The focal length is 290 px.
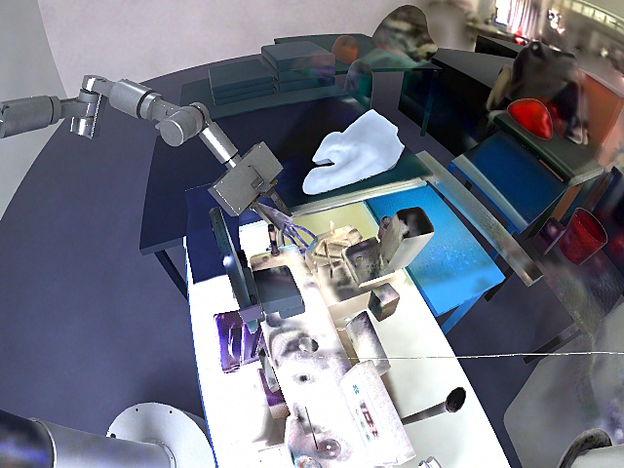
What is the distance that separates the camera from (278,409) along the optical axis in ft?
1.712

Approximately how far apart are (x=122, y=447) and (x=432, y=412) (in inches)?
33.01

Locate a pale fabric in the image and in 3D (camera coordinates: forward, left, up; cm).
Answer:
(375, 137), at (103.5, -23.9, 36.0)

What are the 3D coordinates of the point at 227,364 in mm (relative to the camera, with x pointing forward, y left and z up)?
(584, 187, -288)

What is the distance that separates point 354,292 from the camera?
47.7 centimetres

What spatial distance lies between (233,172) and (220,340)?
38.2 cm

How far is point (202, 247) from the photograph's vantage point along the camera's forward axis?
79.3cm

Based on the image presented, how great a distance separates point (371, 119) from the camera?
1043 millimetres

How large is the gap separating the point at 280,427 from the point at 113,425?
2.977ft

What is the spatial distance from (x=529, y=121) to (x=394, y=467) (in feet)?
5.999

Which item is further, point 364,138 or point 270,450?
point 364,138

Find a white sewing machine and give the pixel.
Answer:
(337, 403)

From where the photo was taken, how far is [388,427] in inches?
10.13

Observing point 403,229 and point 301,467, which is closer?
point 301,467

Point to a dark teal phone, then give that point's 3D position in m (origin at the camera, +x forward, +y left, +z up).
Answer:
[237, 283], at (0.274, 0.072, -0.048)

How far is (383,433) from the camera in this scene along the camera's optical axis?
0.839ft

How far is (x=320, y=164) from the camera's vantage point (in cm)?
107.2

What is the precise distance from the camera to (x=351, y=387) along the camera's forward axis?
12.55 inches

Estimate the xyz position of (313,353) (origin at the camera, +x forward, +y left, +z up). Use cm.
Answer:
(38.4, -0.2, -16.7)

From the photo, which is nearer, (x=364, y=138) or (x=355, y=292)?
(x=355, y=292)
